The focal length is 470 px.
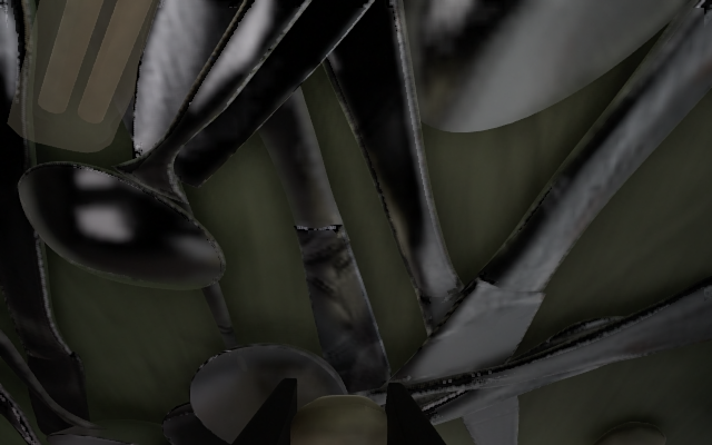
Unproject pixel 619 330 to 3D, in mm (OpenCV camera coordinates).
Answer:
(68, 28, 121)

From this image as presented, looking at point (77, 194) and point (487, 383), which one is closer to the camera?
point (77, 194)

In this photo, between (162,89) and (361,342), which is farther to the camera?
(361,342)

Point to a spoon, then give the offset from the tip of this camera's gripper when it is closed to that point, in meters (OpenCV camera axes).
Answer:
(96, 241), offset (-0.047, -0.036, -0.013)

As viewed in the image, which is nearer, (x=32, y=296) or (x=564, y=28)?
(x=564, y=28)

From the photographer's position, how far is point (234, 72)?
0.07 meters

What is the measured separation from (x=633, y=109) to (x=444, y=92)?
32mm

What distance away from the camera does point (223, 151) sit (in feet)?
0.27

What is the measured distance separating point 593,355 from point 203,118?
0.372ft

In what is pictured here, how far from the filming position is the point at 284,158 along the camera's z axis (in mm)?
88

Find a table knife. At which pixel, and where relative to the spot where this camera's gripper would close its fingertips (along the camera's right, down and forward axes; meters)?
(521, 282), offset (0.042, -0.026, 0.006)

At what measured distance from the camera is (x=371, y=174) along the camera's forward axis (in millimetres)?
94

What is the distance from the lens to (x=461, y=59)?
0.243 feet

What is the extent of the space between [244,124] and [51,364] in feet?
0.39

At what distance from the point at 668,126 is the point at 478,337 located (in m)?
0.07

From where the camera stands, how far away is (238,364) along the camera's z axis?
14.3 centimetres

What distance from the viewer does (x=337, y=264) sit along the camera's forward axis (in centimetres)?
11.0

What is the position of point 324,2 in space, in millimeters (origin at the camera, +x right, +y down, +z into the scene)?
(-4, -31, 66)

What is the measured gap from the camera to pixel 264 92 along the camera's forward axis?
0.07 m
